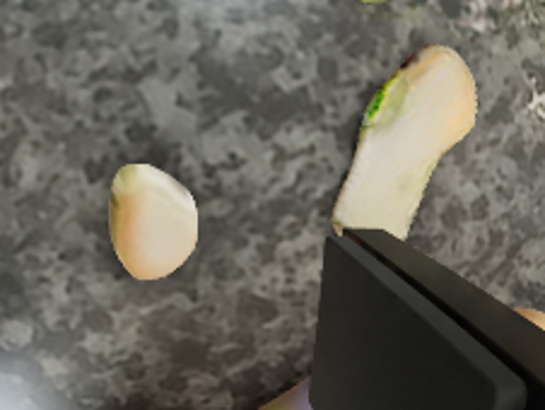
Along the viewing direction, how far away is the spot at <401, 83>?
140 millimetres.

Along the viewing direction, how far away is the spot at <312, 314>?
153 millimetres.

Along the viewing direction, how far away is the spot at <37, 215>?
132 millimetres.

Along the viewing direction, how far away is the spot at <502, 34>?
149 millimetres.

